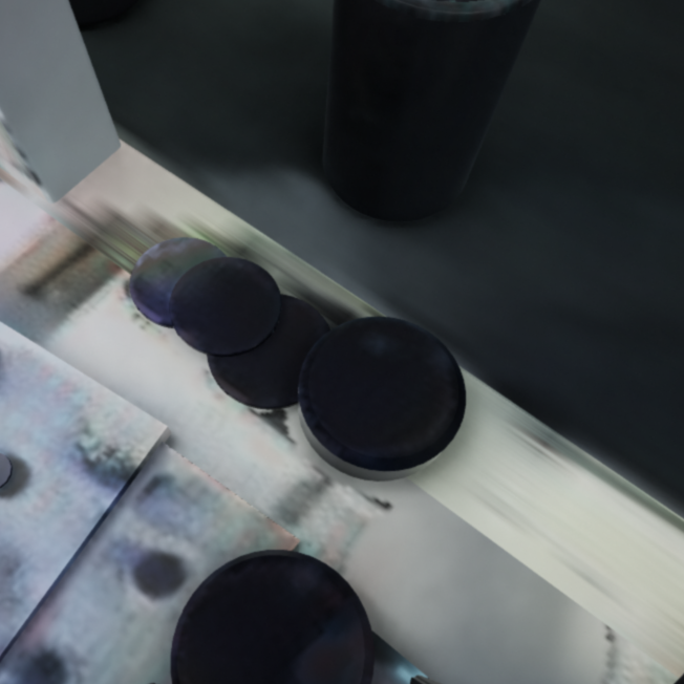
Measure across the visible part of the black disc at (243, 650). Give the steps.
True size ≈ 5.8 cm
Opposite edges: (171, 648), (374, 654)
Apparent size = √((374 − 171)² + (654 − 648)²) = 203 px
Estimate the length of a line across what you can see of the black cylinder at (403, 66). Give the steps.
True size ≈ 6.8 cm
Opposite edges: (329, 61), (510, 74)
Apparent size = √((510 − 329)² + (74 − 61)²) = 181 px
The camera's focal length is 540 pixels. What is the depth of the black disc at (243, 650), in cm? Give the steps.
Depth = focal length × true size ÷ apparent size = 540 × 5.8 ÷ 203 = 15.4 cm
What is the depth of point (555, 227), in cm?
26.0
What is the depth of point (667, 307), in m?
0.24
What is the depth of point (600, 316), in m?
0.24
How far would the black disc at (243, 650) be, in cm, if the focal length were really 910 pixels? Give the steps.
Depth = focal length × true size ÷ apparent size = 910 × 5.8 ÷ 203 = 26.0 cm
